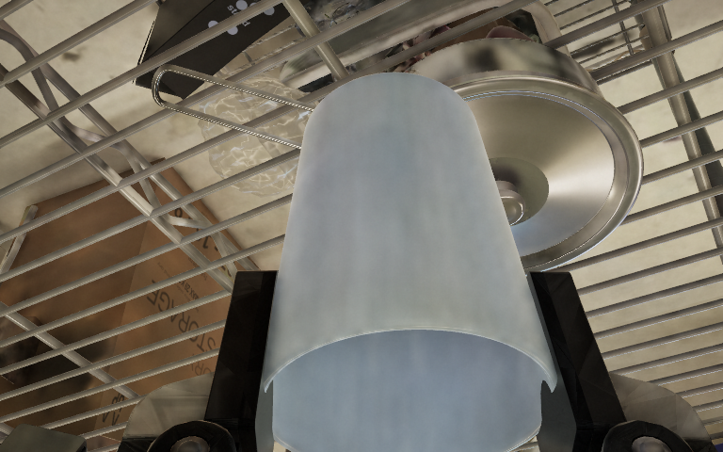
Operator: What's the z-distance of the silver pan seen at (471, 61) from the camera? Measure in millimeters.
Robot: 239 millimeters
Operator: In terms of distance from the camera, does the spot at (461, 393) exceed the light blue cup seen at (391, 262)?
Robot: yep
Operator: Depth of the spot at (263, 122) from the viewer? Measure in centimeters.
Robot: 28.2 centimeters
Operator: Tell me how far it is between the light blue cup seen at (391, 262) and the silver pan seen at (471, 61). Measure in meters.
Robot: 0.143 meters
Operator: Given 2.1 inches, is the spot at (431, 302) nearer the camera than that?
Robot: nope
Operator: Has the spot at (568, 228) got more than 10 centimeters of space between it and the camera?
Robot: yep
